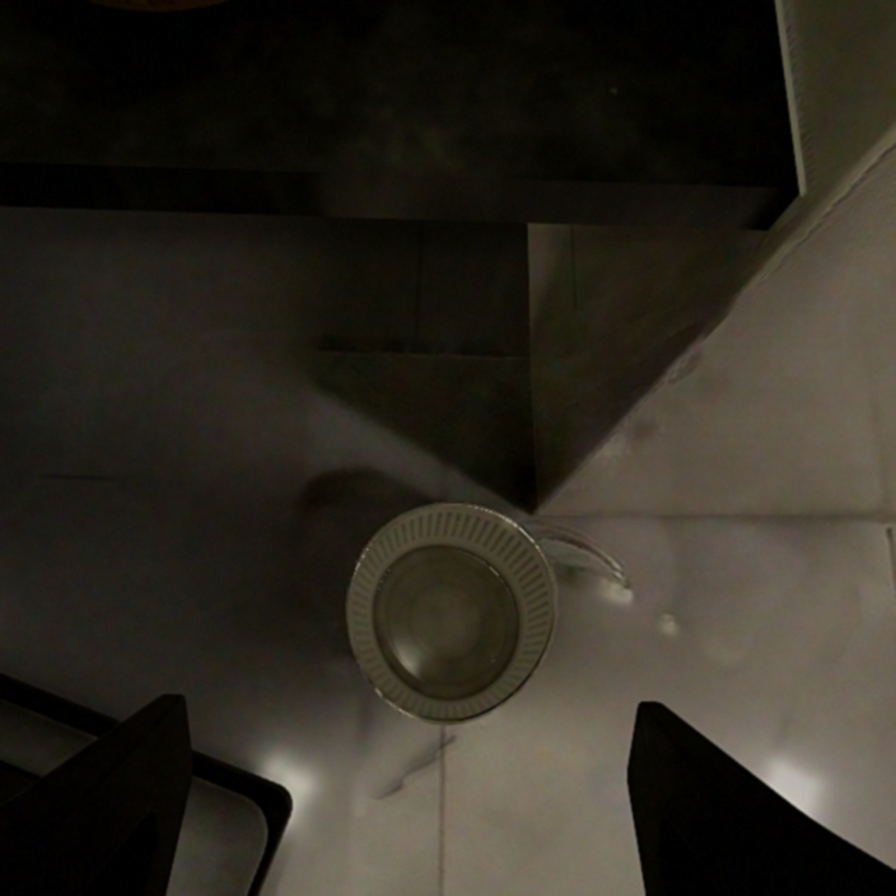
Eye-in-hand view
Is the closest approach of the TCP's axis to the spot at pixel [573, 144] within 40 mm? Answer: Nope.
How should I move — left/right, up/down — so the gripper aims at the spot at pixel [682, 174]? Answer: 107 mm to the right, then 53 mm up.
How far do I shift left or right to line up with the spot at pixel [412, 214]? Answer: 6 mm to the left.
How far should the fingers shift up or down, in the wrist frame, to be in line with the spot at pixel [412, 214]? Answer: 34 mm up.
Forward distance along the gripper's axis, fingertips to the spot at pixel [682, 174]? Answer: About 262 mm.
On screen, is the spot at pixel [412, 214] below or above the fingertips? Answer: Above.
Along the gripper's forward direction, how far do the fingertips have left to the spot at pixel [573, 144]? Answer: About 269 mm.
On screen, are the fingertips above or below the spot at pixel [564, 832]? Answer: Above.
